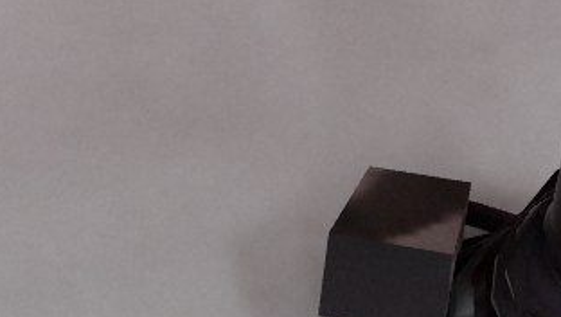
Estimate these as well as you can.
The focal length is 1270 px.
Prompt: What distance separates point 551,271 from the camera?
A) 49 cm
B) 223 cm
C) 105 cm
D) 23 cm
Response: D

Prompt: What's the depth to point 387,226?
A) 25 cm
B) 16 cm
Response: A

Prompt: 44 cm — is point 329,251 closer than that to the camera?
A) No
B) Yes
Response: B

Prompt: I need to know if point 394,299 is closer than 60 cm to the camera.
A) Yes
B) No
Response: A

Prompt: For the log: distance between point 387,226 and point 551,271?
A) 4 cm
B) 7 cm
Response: A

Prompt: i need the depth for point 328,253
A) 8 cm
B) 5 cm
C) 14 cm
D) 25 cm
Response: D

